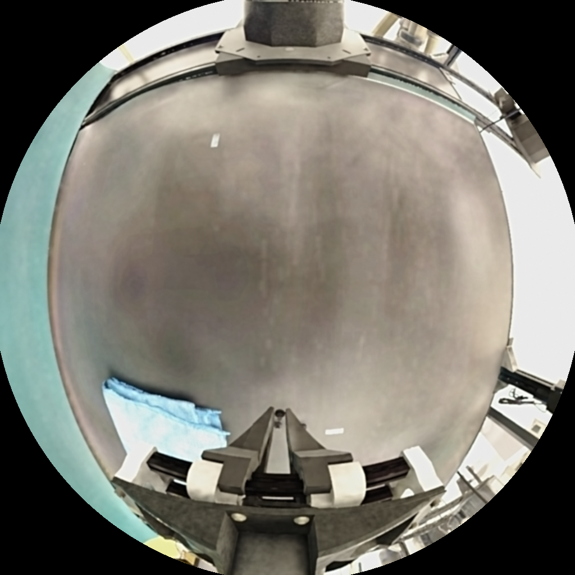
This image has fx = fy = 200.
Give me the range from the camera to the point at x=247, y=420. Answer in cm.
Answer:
16.5 cm from the camera.
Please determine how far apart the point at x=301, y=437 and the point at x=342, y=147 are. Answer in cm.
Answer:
Around 23.8 cm.
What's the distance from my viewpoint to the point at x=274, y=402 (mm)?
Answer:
The camera is 164 mm from the point at x=274, y=402.
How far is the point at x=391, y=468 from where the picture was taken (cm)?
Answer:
The point at x=391, y=468 sits about 6.3 cm away.
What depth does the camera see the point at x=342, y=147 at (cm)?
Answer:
The depth is 15.8 cm.
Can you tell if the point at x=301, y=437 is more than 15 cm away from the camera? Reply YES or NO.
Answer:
NO.
